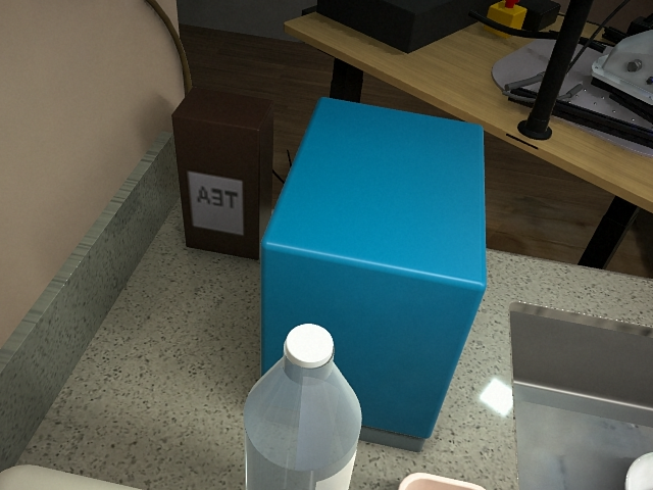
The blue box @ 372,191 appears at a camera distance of 46.7 cm.
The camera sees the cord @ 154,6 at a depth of 64.7 cm.
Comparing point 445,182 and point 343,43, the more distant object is point 343,43.
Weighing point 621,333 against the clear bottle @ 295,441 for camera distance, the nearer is the clear bottle @ 295,441.
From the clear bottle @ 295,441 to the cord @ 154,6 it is 51.3 cm.
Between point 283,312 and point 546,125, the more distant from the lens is point 546,125.
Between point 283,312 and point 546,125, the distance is 82.2 cm.
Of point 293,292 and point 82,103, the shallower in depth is point 293,292.
